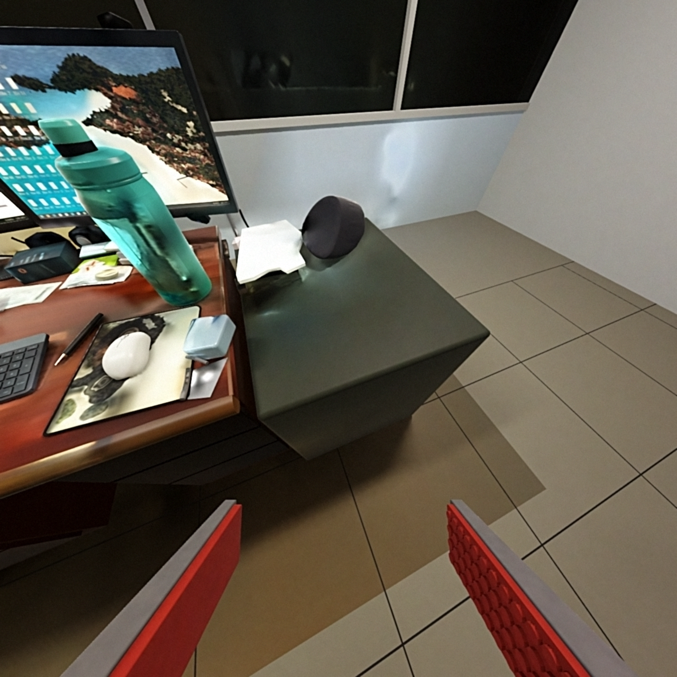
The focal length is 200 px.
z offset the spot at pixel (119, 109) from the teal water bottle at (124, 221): 0.10 meters
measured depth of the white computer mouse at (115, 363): 0.35 meters
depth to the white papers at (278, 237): 0.67 meters
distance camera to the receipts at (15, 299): 0.50 meters
